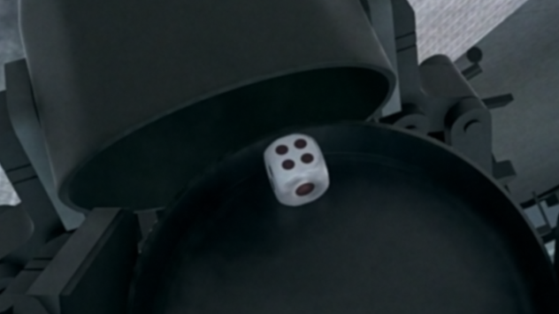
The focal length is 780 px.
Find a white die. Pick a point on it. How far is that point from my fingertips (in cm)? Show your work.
Where the fingertips would meet: at (345, 246), depth ~ 15.6 cm
White die: at (289, 165), depth ~ 16.0 cm
Forward = object depth - fingertip depth = 16.0 - 15.6 = 0.4 cm
Right of the fingertips ~ -1.1 cm
Down from the fingertips ~ -1.6 cm
Distance = sqrt(forward**2 + right**2 + down**2) = sqrt(0.4**2 + (-1.1)**2 + (-1.6)**2) = 2.0 cm
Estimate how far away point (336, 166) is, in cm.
17.5
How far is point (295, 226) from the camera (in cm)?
16.6
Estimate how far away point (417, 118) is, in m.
0.20
